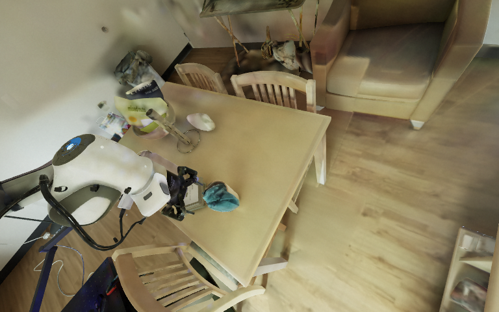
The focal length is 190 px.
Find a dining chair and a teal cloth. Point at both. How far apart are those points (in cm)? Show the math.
Dining chair: at (125, 274), depth ≈ 74.8 cm
Teal cloth: at (220, 200), depth ≈ 68.4 cm
Difference across the image ≈ 49.4 cm
Depth difference = 74.8 − 68.4 = 6.4 cm
Distance = √(difference across the image² + depth difference²) = √(49.4² + 6.4²) = 49.8 cm
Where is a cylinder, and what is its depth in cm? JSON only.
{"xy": [161, 123], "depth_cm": 91.5}
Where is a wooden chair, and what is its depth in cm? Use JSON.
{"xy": [242, 81], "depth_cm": 104.0}
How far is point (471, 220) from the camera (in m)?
1.051
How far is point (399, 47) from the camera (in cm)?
120.7
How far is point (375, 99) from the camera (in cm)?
131.1
